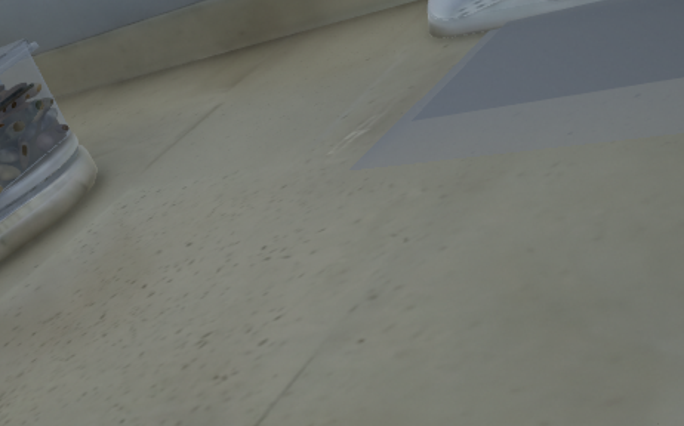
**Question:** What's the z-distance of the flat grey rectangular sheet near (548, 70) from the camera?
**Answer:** From the viewpoint of this photo, the flat grey rectangular sheet near (548, 70) is 57.2 centimetres away.

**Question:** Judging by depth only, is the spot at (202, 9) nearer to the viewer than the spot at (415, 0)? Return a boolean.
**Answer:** false

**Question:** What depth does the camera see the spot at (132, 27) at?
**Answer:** Looking through the camera, the spot at (132, 27) is about 108.9 centimetres away.

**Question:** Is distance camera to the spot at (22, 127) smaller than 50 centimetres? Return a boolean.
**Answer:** false

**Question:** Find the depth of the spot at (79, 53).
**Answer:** The depth of the spot at (79, 53) is 116.3 centimetres.

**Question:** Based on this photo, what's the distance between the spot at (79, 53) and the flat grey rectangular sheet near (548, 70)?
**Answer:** From the spot at (79, 53) to the flat grey rectangular sheet near (548, 70) it is 71.4 centimetres.

